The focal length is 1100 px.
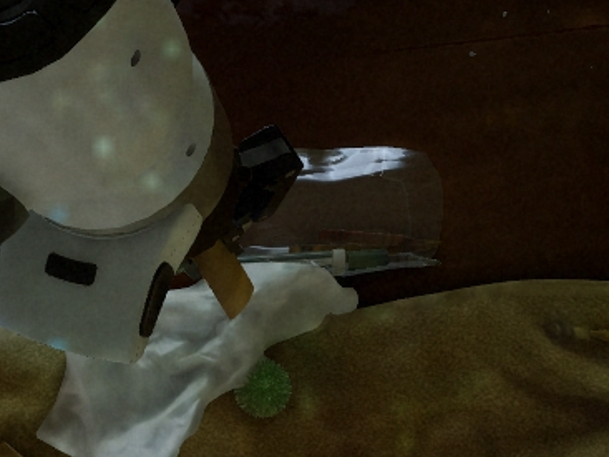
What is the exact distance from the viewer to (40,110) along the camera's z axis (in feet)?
1.009

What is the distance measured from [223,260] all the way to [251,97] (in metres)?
0.201

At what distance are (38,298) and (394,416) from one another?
1.242 ft

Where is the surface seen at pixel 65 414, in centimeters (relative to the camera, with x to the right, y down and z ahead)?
(-16.1, 12.6, 73.5)

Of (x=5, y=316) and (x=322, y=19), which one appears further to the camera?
(x=322, y=19)

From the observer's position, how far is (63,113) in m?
0.313

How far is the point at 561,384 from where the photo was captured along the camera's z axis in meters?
0.763

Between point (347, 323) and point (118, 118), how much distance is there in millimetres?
452

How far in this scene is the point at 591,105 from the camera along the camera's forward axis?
81.5cm

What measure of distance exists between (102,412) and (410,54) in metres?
0.339

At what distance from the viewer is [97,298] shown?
42.6 centimetres

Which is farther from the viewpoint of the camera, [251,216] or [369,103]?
[369,103]

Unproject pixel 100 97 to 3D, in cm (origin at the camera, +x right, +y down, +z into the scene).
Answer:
(-6.0, -3.8, 31.7)

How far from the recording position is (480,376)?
30.13 inches

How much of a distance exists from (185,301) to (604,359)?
0.955 ft

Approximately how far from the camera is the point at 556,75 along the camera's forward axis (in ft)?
2.680

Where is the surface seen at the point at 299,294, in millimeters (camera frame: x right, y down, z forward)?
(-3, 44, 734)

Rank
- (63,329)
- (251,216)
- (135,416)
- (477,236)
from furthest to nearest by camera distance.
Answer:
(477,236) > (135,416) > (251,216) > (63,329)

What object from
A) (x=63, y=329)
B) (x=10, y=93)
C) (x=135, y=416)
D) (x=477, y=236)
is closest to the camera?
(x=10, y=93)

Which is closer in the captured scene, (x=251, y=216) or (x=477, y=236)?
(x=251, y=216)

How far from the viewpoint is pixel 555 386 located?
76.3 cm

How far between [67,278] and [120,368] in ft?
0.994

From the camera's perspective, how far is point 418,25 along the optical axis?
32.07 inches
